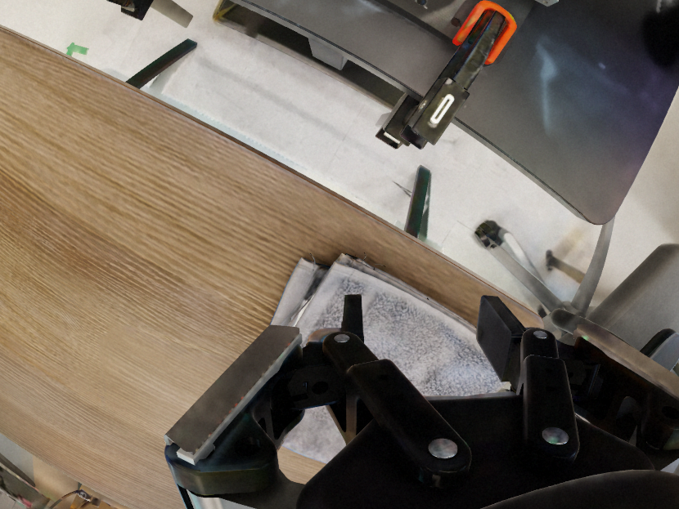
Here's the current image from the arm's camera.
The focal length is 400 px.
[request] Depth reading at the spot at (408, 268)?
[A] 5.1 inches
[B] 11.1 inches
[C] 53.0 inches
[D] 24.3 inches
[reply] B
[request] Estimate how far from the lens the spot at (45, 104) is.
[A] 16.7 inches
[B] 9.1 inches
[reply] B
[request] Compare the depth of the spot at (497, 471) and the spot at (326, 323). Which is farther?
[A] the spot at (497, 471)
[B] the spot at (326, 323)
[reply] B
[request] please estimate depth for the spot at (558, 164)
[A] 2.9 inches
[B] 1.5 inches
[C] 9.9 inches
[D] 5.3 inches
[reply] C
[request] What's the straight distance from the spot at (558, 164) over to the spot at (497, 471)?
[A] 22.2 inches
[B] 9.8 inches
[C] 33.4 inches
[D] 14.7 inches
[reply] B
